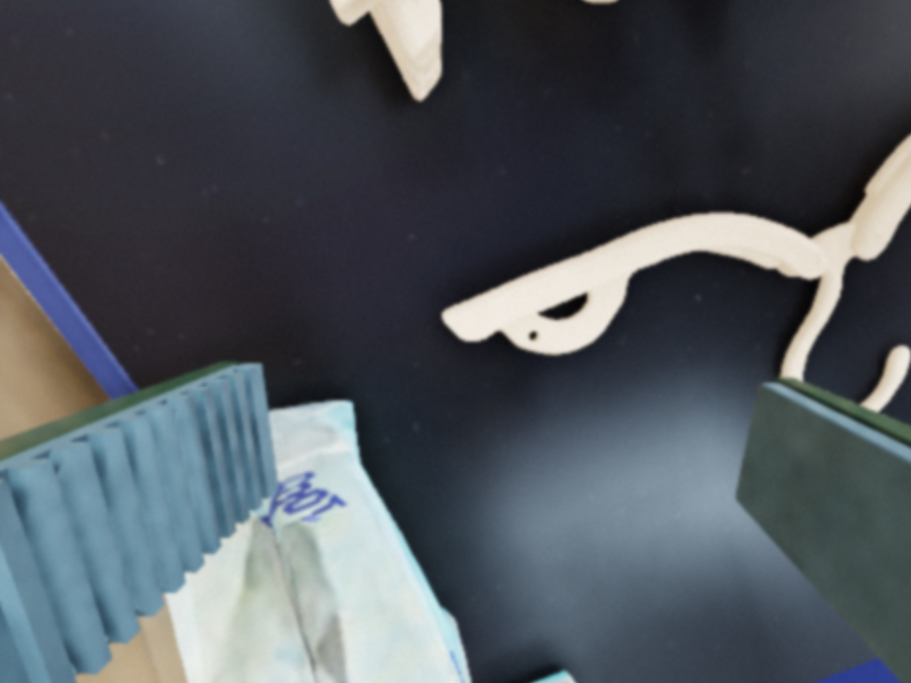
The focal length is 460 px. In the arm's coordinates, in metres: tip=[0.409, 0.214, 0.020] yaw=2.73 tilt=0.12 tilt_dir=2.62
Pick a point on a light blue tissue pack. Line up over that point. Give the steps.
Light blue tissue pack: pixel (356, 617)
Spot straight below the gripper: (478, 341)
Error right in the image ~ -0.038 m
Error up in the image ~ -0.073 m
Image right, in the arm's axes = (cos(yaw), sin(yaw)) = (cos(2.73), sin(2.73)) = (-0.916, 0.400)
Image up, in the arm's axes = (-sin(yaw), cos(yaw)) = (-0.400, -0.916)
Move = error right * image right + error up * image up = -0.038 * (-0.916, 0.400) + (-0.073) * (-0.400, -0.916) = (0.064, 0.052) m
Goal = tip + move = (0.409, 0.214) + (0.064, 0.052) = (0.473, 0.266) m
Length of the move = sqrt(0.064**2 + 0.052**2) = 0.082 m
Lined up already (within 0.02 m)? 0.082 >= 0.02, so no
